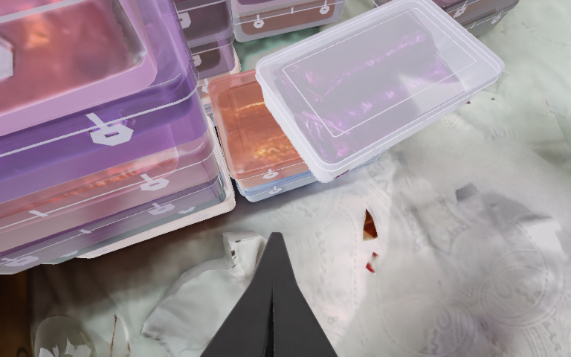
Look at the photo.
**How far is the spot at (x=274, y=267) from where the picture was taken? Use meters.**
About 0.096 m.

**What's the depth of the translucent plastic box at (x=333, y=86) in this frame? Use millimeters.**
Close to 193 mm.

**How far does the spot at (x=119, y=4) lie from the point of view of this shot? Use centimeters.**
6.5 cm, roughly.

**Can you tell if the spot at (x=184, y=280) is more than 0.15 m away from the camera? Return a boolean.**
True

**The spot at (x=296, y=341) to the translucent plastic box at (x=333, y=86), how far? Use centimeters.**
About 16.5 cm apart.

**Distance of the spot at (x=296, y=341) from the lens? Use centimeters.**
That's 6.9 cm.

